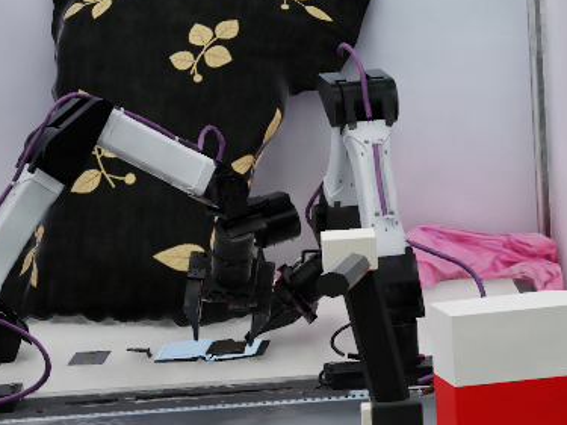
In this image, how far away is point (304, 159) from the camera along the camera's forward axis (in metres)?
4.109

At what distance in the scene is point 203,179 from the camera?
11.247ft

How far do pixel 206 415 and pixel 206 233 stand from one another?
0.640m

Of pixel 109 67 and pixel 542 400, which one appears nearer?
pixel 542 400

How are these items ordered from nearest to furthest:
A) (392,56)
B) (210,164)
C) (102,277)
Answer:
(210,164) < (102,277) < (392,56)

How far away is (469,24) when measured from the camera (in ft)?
13.368

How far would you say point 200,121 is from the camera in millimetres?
3868

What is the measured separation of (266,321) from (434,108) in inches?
27.46

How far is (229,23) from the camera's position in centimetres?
392.6

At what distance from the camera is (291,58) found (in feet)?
13.141

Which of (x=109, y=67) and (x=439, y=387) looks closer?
(x=439, y=387)

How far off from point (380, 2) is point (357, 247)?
5.326ft

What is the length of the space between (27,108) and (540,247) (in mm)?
879

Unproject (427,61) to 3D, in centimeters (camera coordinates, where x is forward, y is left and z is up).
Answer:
(408.4, -23.8, 25.1)

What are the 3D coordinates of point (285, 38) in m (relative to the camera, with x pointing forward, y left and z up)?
(3.992, -0.002, 0.282)

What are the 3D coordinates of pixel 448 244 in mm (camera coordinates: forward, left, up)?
(4054, -272, -52)

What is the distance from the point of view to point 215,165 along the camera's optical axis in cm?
343.4

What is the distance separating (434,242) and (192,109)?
1.581 ft

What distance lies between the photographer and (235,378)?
3.446m

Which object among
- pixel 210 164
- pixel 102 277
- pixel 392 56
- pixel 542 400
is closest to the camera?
pixel 542 400

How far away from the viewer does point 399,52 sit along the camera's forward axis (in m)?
4.081

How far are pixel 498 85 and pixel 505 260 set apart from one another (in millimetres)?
298

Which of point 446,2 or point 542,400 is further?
point 446,2
